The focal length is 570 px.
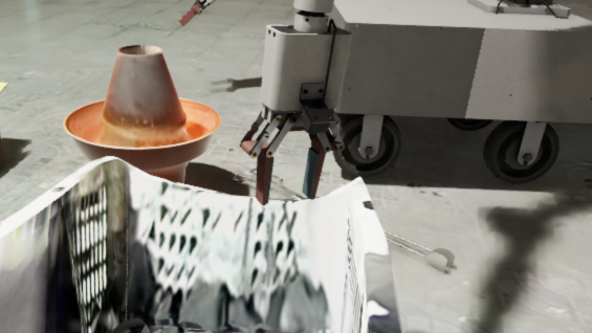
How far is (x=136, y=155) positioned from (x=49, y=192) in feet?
1.511

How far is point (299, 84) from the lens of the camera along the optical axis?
1.988 ft

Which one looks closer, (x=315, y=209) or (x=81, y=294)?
(x=81, y=294)

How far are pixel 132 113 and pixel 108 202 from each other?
391mm

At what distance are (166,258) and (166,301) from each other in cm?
6.6

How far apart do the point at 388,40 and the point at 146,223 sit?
67.7 centimetres

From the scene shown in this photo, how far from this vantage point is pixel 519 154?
1407 mm

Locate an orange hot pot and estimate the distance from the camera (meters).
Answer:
[174,132], 1.146 meters

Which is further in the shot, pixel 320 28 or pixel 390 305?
pixel 320 28

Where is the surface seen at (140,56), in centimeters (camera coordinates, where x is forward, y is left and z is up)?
(109.0, 29.7, 21.1)

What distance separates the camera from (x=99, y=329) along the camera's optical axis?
2.396 ft

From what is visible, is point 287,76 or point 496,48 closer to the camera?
point 287,76

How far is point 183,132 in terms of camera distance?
1.182m

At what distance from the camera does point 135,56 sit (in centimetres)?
108.8

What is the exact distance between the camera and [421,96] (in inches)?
50.25

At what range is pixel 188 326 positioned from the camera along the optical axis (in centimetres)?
81.4

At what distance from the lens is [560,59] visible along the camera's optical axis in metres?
1.260

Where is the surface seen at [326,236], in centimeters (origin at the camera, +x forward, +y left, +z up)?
(77.9, -4.0, -9.5)
